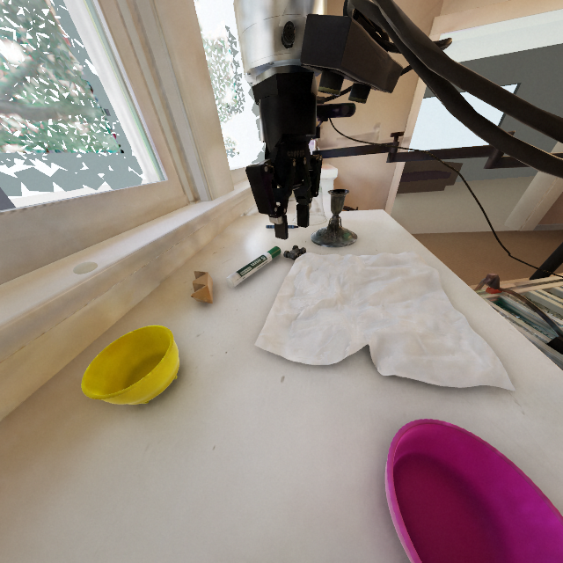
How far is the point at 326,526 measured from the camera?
89 millimetres

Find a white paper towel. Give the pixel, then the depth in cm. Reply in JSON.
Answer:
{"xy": [314, 332], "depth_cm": 17.4}

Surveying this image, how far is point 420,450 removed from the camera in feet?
0.330

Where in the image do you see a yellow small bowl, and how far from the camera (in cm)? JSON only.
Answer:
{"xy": [149, 374], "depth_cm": 12.3}

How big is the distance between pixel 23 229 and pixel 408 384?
40.1 centimetres

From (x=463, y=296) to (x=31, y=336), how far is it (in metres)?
0.420

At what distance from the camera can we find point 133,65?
28.9 cm

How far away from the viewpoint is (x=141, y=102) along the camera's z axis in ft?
0.997

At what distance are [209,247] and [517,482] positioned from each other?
1.447 feet

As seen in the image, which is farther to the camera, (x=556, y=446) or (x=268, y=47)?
(x=268, y=47)

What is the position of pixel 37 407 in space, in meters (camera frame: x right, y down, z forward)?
(-0.206, 0.107, 0.148)

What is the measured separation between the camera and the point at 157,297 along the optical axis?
257 mm

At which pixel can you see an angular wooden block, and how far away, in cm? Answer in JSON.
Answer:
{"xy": [202, 278], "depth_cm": 24.9}

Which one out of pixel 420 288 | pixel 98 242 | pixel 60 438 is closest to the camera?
pixel 60 438

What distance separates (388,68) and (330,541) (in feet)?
1.139

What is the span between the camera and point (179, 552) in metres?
0.087

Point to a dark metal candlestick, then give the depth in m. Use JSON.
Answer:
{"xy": [331, 238], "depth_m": 0.342}

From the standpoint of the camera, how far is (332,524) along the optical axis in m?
0.089

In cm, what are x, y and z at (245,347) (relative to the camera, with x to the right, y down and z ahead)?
(-3.6, 6.7, 17.8)

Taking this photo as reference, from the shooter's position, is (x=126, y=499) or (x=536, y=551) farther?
(x=126, y=499)

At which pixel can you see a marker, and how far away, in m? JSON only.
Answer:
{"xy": [247, 269], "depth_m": 0.270}

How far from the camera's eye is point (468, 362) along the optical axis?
13.4 centimetres
